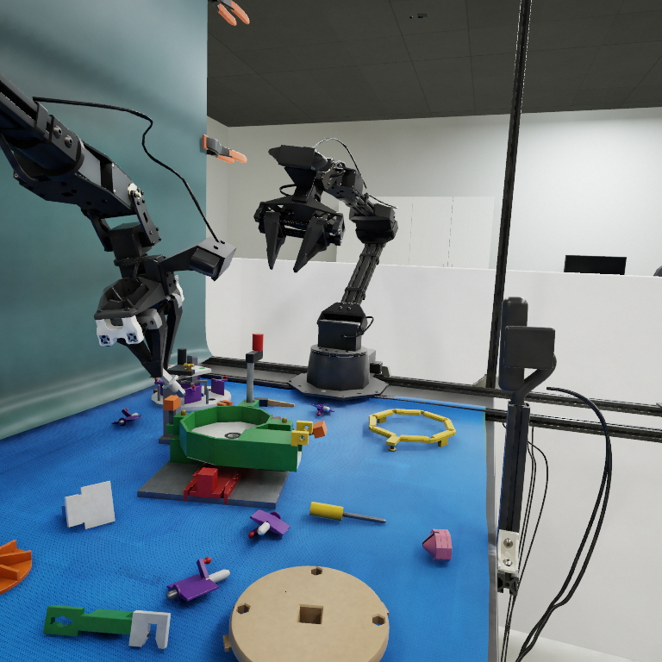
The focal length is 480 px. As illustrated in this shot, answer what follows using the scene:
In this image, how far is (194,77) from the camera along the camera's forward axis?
3.752 feet

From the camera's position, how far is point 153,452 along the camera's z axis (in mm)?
693

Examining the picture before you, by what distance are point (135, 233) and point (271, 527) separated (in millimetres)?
352

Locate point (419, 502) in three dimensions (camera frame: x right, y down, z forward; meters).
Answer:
(0.106, 0.207, 0.581)

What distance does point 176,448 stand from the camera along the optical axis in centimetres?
64.0

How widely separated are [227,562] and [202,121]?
3.482 feet

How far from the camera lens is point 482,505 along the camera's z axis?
1.908 ft

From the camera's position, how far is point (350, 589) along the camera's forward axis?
15.09 inches

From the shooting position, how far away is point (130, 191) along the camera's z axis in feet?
1.701

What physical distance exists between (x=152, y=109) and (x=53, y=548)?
878mm

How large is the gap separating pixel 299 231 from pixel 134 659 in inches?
25.26

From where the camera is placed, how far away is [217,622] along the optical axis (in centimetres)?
37.7

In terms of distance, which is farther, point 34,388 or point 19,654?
point 34,388

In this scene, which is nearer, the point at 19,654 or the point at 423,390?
the point at 19,654

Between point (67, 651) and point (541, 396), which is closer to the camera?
point (67, 651)

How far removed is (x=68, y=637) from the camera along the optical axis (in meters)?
0.357

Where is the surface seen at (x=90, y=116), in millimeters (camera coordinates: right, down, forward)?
(-429, -382, 863)

